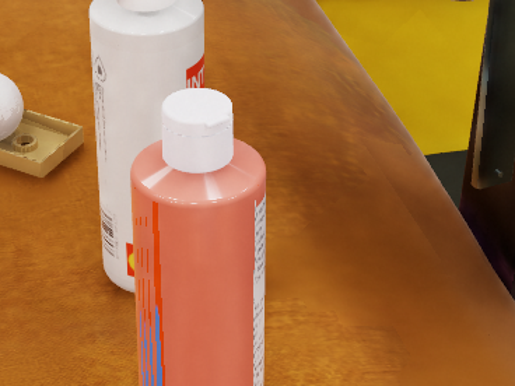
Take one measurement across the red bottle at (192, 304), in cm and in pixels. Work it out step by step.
Real size ~ 5.0 cm
Edge pixels: (135, 306), (264, 303)
Size in pixels = sqrt((264 - 135)**2 + (306 - 303)**2) = 129 px
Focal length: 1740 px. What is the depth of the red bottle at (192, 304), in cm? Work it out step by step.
Depth = focal length * real size / size in pixels = 1740 * 5.0 / 129 = 67.4 cm
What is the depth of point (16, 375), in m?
0.775
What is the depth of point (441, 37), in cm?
196.9
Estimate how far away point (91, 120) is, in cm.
94.8
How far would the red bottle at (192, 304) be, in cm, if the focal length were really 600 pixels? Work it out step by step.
Depth = focal length * real size / size in pixels = 600 * 5.0 / 129 = 23.3 cm
